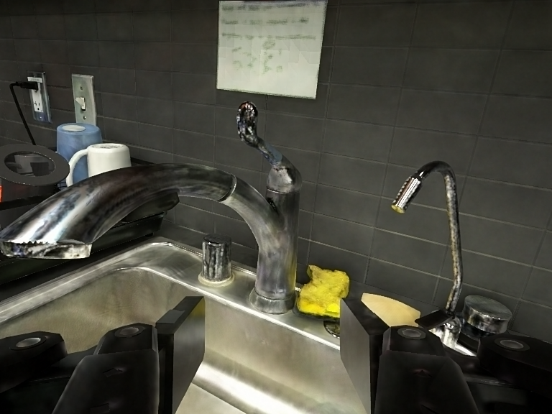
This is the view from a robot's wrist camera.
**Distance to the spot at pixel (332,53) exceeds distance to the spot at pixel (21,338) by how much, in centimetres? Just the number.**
38.7

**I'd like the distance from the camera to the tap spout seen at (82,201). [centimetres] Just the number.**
22.0

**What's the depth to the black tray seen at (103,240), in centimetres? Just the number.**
52.2

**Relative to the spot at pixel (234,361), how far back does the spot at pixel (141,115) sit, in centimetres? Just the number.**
17.8

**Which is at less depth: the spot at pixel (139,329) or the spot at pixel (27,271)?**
spot at pixel (139,329)

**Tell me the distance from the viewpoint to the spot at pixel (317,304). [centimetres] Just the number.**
42.2

